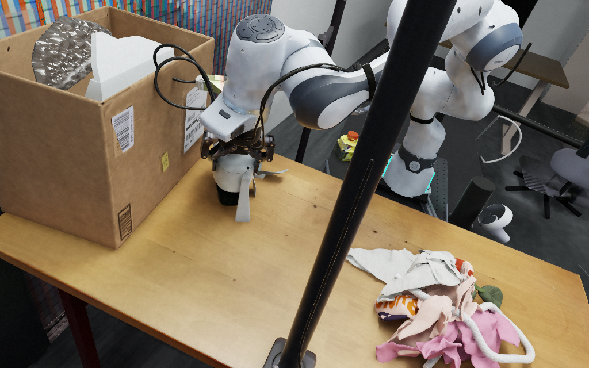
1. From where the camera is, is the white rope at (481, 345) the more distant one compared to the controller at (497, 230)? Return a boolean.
False
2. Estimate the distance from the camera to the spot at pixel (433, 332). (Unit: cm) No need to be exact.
62 cm
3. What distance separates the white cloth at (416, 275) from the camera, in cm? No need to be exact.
70 cm
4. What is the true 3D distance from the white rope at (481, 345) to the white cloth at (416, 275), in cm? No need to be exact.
15 cm
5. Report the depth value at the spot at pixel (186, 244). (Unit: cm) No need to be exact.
77 cm
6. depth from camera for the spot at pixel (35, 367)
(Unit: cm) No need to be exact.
132 cm
